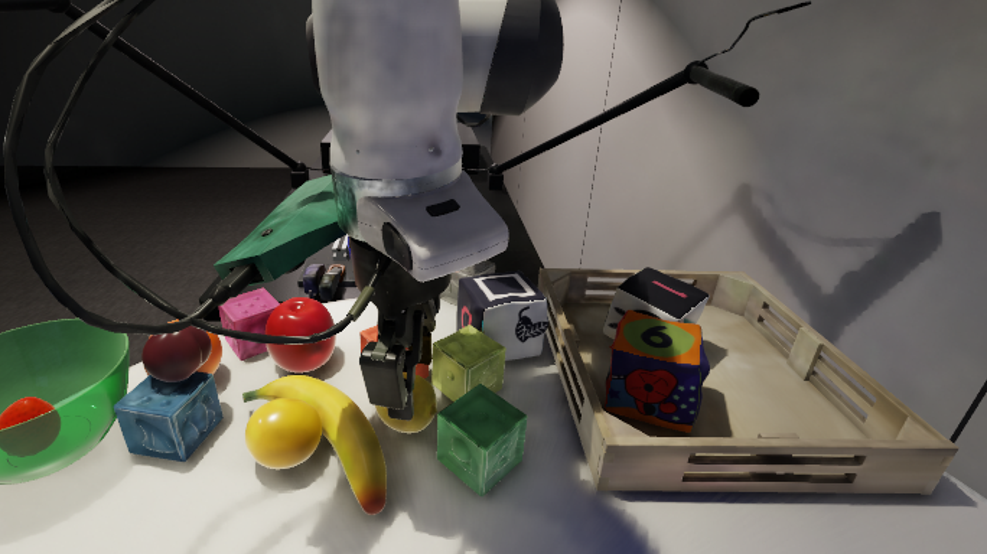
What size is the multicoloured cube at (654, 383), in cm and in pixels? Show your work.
Real size ≈ 9.9 cm
Opposite edges: (646, 422), (669, 321)
Size in the image = √((669 - 646)² + (422 - 321)²) = 104 px
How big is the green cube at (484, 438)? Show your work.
Real size ≈ 8.0 cm
Opposite edges: (446, 406), (515, 465)
Size in the image = √((515 - 446)² + (465 - 406)²) = 91 px
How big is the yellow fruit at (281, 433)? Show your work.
Real size ≈ 5.9 cm
Opposite edges: (245, 433), (321, 433)
Size in the image = 321 - 245 = 76 px
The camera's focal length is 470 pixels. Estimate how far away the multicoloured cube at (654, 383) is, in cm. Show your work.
Distance = focal length × real size / size in the image = 470 × 9.9 / 104 = 44.7 cm
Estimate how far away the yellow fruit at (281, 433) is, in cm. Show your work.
Distance = focal length × real size / size in the image = 470 × 5.9 / 76 = 36.5 cm
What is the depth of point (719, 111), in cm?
121.1
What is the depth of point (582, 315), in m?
0.625
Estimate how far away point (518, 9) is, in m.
0.322
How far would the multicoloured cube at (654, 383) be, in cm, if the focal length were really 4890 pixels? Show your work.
Distance = focal length × real size / size in the image = 4890 × 9.9 / 104 = 465.5 cm
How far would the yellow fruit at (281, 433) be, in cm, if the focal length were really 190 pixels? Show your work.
Distance = focal length × real size / size in the image = 190 × 5.9 / 76 = 14.8 cm
